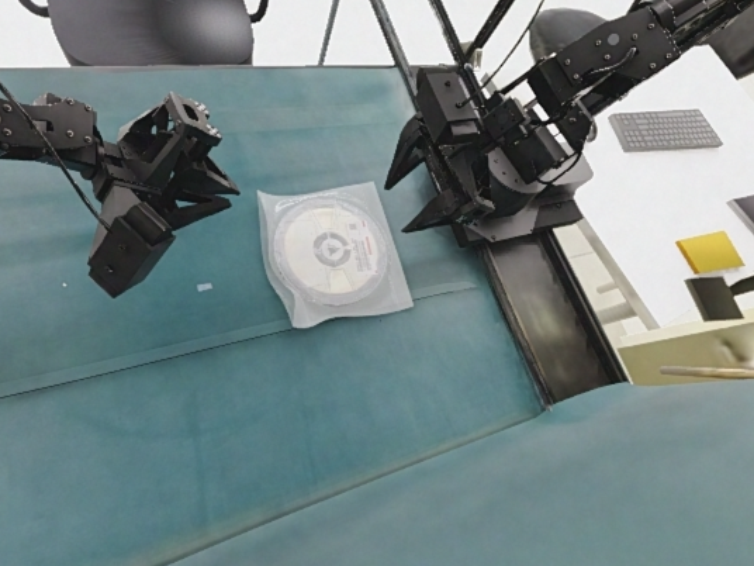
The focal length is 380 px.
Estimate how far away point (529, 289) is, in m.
0.67
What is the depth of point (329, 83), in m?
0.70
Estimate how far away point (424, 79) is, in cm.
35.5
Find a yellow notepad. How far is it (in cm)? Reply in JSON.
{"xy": [708, 252], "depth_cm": 84.8}
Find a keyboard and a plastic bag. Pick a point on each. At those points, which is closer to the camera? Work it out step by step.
Keyboard: at (689, 126), depth ≈ 98.6 cm
Plastic bag: at (358, 263), depth ≈ 58.1 cm
Comparison: 58.1 < 98.6
Closer: plastic bag
